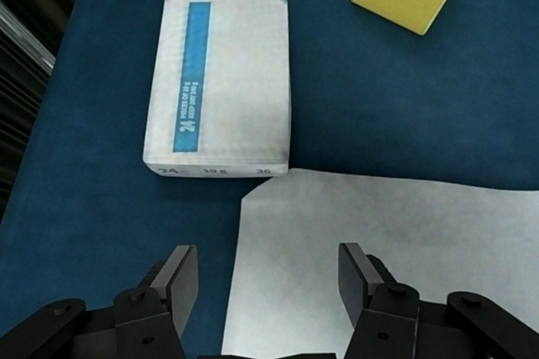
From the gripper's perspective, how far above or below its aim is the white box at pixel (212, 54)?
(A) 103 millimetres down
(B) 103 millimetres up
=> (B)
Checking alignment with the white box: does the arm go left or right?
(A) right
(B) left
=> (B)
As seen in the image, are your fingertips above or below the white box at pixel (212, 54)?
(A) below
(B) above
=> (A)
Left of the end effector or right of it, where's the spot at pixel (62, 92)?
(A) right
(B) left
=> (B)
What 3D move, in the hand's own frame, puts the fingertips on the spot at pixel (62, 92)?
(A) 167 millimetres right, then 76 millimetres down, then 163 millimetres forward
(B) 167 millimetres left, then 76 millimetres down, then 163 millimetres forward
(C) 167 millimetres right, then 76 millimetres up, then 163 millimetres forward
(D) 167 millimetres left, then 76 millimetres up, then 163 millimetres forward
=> (D)
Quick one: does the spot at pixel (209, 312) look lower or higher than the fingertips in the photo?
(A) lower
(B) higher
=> (A)
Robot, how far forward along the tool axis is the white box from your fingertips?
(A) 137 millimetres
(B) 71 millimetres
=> (A)
